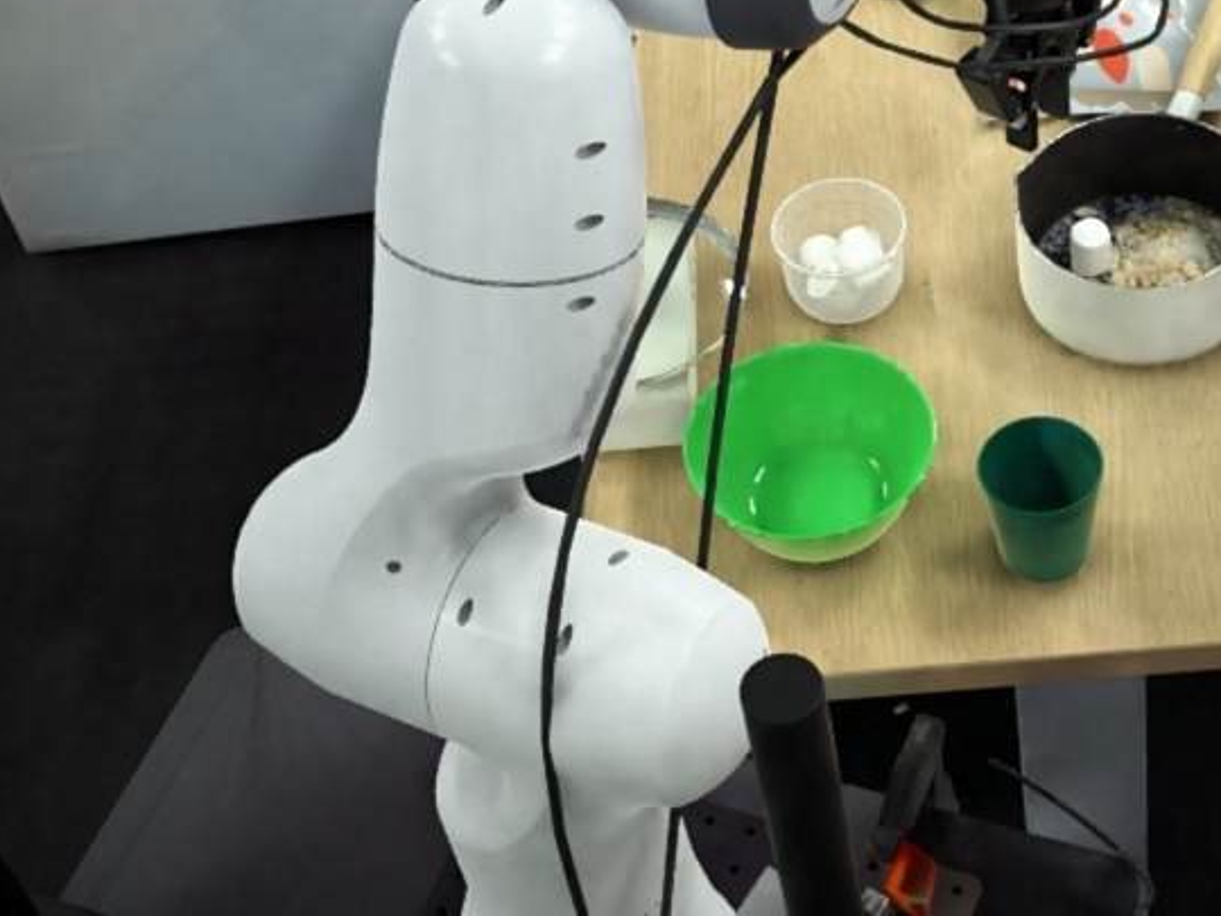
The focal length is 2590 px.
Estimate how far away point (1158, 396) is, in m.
1.685
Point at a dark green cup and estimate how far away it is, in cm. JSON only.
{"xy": [1050, 458], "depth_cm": 159.5}
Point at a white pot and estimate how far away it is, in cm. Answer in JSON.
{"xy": [1133, 310], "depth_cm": 165.8}
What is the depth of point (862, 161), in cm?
186.2
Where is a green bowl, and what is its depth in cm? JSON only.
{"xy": [801, 467], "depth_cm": 167.3}
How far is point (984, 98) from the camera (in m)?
1.591
